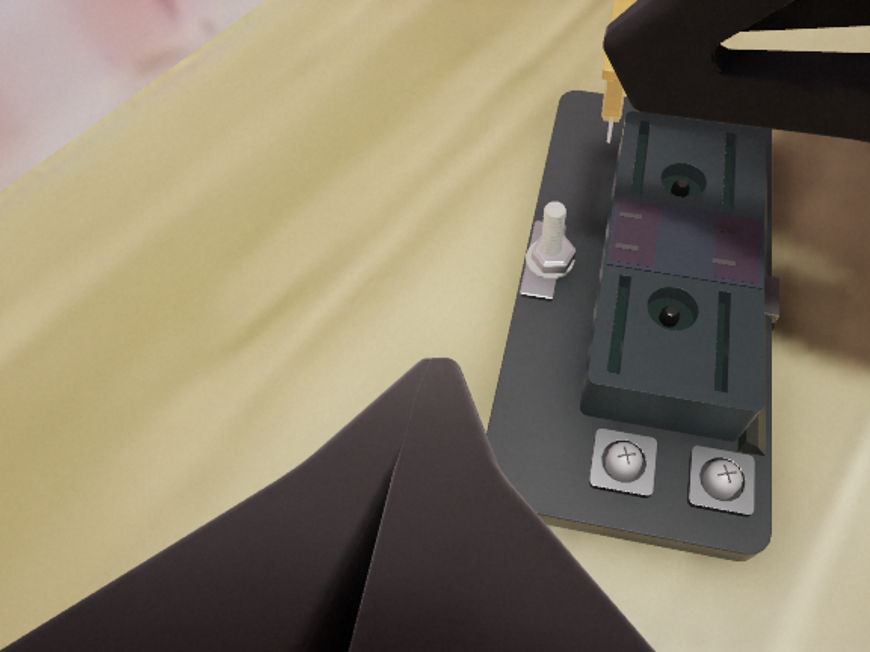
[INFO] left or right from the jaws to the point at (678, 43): right
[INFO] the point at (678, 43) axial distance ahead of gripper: 0.033 meters
